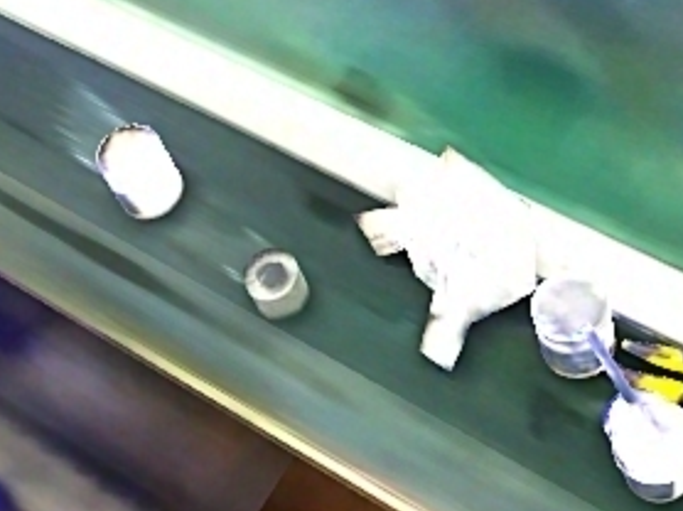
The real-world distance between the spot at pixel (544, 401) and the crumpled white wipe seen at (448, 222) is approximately 15.6 centimetres.
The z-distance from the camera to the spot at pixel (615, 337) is 111.8 centimetres.
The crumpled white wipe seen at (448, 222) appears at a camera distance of 115.8 centimetres.
